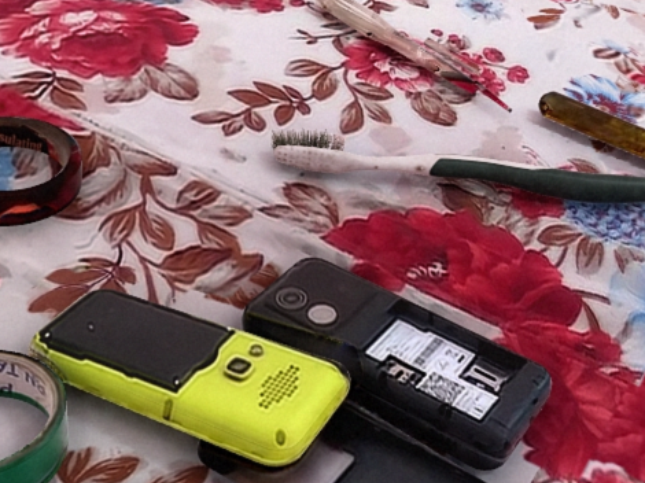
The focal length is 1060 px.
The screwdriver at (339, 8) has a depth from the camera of 60 cm.
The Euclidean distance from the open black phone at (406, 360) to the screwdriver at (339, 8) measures 28 cm.
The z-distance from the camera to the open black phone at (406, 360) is 38 cm.
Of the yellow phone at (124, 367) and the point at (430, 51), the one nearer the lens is the yellow phone at (124, 367).
